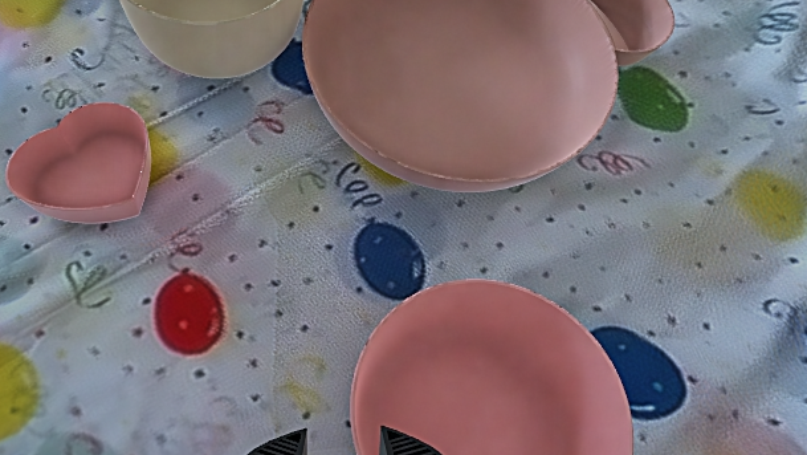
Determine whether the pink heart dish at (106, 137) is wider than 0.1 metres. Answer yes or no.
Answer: no
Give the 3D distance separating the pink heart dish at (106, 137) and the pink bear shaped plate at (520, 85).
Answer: 0.243 metres
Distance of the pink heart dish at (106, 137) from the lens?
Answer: 0.319 metres
